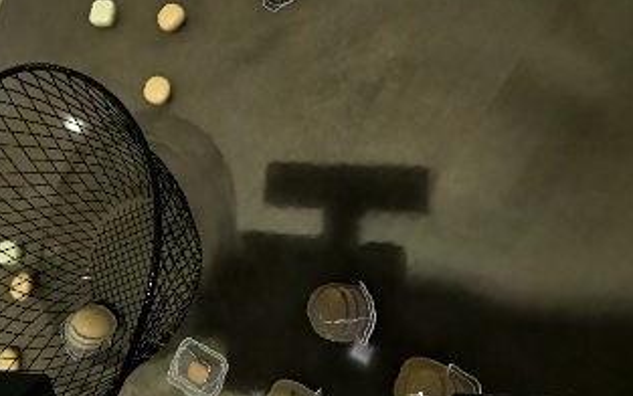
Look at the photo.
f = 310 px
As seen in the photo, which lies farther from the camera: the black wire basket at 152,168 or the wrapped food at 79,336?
wrapped food

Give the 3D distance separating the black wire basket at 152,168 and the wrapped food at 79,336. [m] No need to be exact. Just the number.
0.16

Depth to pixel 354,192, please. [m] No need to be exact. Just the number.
0.22

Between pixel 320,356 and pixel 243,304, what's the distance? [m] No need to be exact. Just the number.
0.06

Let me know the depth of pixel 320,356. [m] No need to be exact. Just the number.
0.19

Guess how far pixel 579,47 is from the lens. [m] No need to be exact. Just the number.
0.23

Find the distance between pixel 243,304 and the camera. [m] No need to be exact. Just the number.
0.21

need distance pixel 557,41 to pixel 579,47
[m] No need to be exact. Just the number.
0.01

